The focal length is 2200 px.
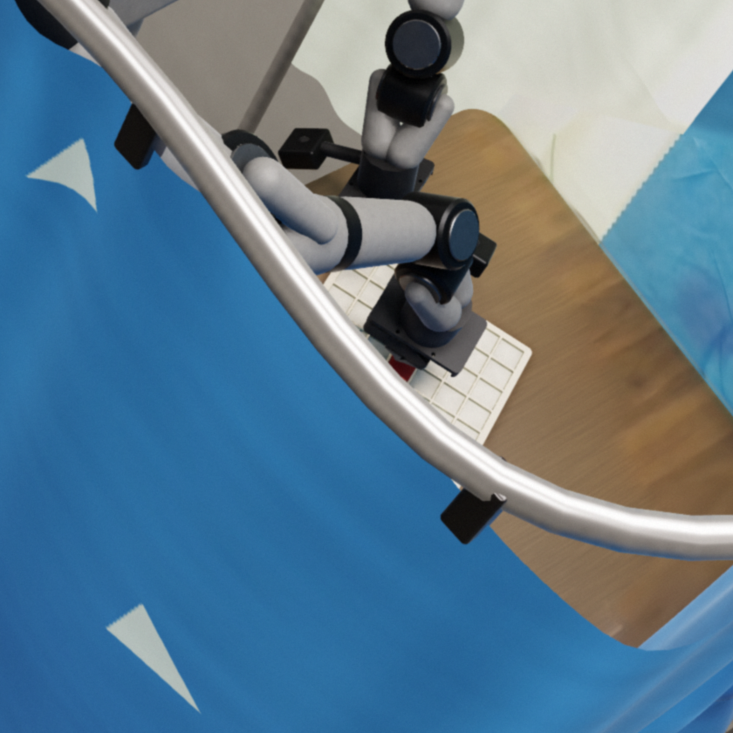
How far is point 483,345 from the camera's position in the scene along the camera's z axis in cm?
222.8

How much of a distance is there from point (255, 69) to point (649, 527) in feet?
7.944

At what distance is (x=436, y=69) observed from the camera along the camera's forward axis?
203.1 cm

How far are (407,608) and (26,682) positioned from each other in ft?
1.403

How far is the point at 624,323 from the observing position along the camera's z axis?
2.317m

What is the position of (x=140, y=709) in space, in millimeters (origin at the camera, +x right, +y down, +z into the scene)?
(-134, 202, 1296)

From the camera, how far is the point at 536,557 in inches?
83.73

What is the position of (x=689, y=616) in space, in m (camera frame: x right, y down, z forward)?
(0.201, 0.156, 1.372)

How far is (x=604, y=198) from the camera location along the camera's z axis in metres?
2.331

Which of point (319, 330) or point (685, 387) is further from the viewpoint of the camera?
point (685, 387)

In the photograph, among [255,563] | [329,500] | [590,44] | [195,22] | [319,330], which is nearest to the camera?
[319,330]

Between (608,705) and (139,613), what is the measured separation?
331 mm

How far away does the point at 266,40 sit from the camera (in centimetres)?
333.9

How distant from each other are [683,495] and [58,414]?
115.4 cm

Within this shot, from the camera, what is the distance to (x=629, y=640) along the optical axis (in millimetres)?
2117

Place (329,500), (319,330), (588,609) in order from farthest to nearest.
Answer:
(588,609)
(329,500)
(319,330)

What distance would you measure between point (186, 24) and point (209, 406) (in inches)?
89.32

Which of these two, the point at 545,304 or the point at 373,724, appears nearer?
the point at 373,724

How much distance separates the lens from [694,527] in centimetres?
96.3

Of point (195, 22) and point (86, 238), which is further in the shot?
point (195, 22)

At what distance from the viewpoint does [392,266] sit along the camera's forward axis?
87.91 inches

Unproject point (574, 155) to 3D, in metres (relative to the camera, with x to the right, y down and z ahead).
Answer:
(0.222, -0.225, 2.344)

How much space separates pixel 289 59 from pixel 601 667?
1735 millimetres
